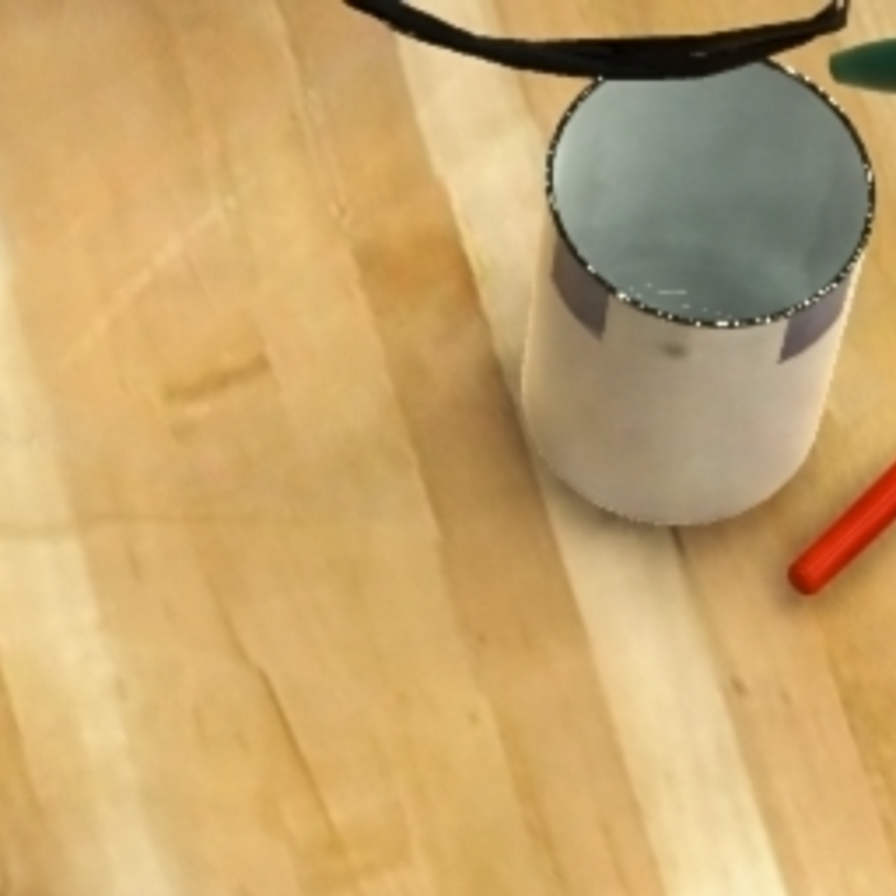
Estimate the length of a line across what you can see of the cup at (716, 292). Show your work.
Physical span ≈ 7.0 cm
Edges: (536, 271), (849, 308)
Apparent span = √((849 - 536)² + (308 - 271)²) = 315 px
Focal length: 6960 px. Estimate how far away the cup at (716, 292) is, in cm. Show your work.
Distance = focal length · physical span / apparent span = 6960 · 7.0 / 315 = 154.7 cm
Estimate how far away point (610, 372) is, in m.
1.537
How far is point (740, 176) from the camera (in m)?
1.579
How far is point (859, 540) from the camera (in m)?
1.588
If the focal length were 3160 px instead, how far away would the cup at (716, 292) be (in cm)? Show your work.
Distance = focal length · physical span / apparent span = 3160 · 7.0 / 315 = 70.2 cm
